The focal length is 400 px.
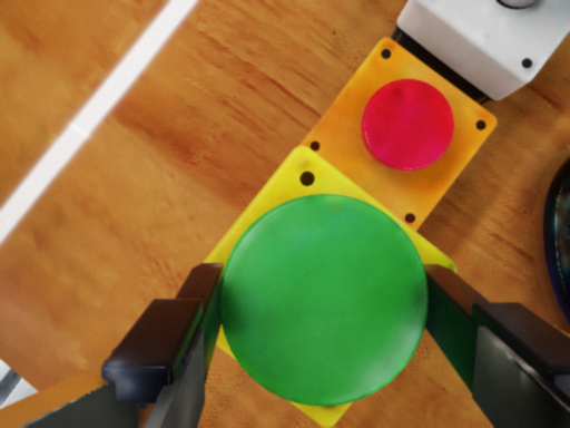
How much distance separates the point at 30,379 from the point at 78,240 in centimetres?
9.4

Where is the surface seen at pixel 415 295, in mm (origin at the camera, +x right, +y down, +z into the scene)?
(37, 23, 111)

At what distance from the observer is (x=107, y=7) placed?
0.26m

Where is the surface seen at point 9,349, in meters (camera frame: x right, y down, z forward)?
(-0.176, 0.087, 0.253)

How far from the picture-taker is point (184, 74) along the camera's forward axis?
25.8cm

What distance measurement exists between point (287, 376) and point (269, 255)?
0.112ft

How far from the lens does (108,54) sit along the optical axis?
0.26m

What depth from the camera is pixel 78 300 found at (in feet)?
0.83

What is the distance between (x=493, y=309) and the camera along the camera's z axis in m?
0.08

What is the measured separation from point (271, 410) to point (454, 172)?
18.2 centimetres

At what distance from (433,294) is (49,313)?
24.5cm

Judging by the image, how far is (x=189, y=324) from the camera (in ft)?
0.24

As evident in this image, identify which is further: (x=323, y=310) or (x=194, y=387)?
(x=323, y=310)

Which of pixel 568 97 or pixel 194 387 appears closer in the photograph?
pixel 194 387

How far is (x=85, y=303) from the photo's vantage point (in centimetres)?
25.4

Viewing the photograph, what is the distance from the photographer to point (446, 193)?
25.7cm

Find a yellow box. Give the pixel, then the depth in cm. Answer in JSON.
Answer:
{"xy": [359, 317], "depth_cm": 10.8}

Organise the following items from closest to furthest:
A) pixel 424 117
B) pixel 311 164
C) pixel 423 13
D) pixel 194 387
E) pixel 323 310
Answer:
pixel 194 387 < pixel 323 310 < pixel 311 164 < pixel 424 117 < pixel 423 13
